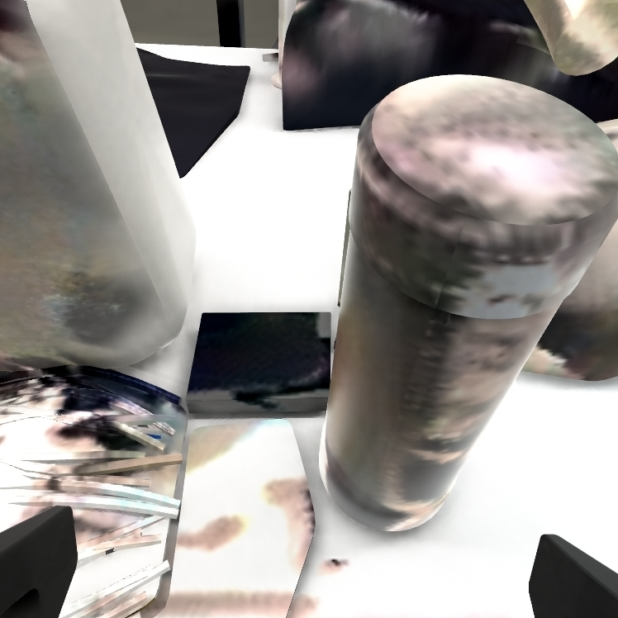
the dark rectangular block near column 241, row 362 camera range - 305mm
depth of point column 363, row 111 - 469mm
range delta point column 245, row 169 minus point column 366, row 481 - 207mm
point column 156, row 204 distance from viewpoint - 274mm
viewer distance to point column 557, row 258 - 124mm
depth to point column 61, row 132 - 214mm
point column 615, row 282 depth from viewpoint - 284mm
